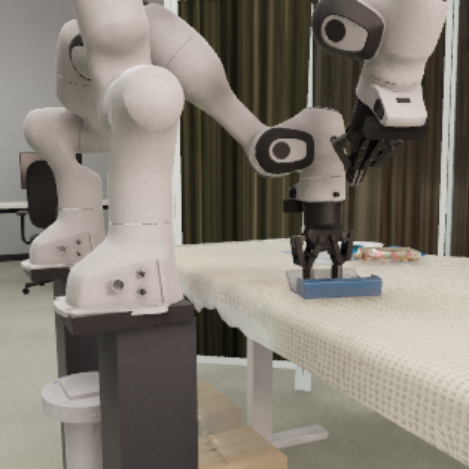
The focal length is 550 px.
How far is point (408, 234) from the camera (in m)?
2.087
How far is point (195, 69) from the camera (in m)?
1.004
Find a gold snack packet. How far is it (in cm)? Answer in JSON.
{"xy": [365, 255], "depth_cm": 148.2}
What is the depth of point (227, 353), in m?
2.580
